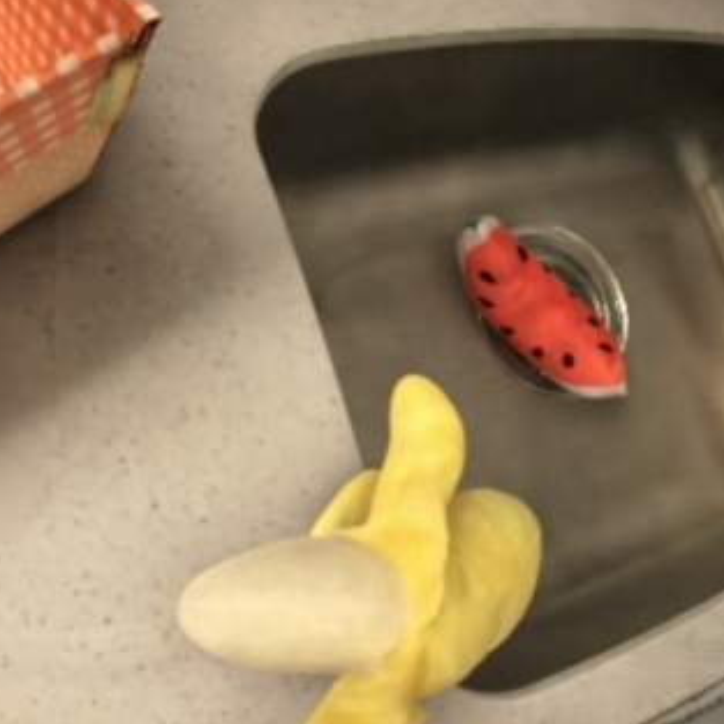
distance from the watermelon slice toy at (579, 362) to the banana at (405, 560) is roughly 0.246 m
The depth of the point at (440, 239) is 0.417 m.
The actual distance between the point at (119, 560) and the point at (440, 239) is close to 0.290 m.
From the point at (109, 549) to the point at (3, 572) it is 0.039 m.
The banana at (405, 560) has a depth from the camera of 0.165 m.
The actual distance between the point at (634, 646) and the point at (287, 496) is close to 0.154 m.
